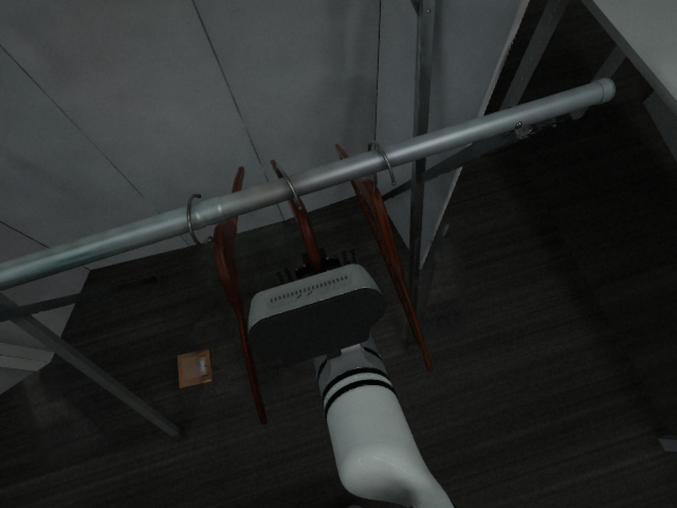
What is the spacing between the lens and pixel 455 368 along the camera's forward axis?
1.509 metres

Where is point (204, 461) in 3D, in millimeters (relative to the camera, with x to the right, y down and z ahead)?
(-474, 736, 1445)

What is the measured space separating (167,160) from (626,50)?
1264 mm

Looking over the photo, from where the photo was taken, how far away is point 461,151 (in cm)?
69.1

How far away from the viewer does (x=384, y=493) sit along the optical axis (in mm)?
268

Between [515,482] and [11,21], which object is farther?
[515,482]

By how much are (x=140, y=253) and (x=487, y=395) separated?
1478 millimetres

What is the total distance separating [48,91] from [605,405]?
1.919 meters

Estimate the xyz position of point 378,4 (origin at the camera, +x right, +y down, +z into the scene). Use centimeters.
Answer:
(9.5, -59.4, 97.4)

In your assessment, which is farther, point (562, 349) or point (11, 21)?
point (562, 349)

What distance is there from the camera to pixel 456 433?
143.1 centimetres

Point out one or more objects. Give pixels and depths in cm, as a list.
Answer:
- brown wooden hanger (315,265): 49.2 cm
- metal clothes rack (525,119): 42.8 cm

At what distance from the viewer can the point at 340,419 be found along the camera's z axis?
28.8cm

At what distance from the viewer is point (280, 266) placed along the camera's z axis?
1.695 meters

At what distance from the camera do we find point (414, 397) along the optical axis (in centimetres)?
148.1

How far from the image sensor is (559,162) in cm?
179.5

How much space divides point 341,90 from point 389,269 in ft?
2.503
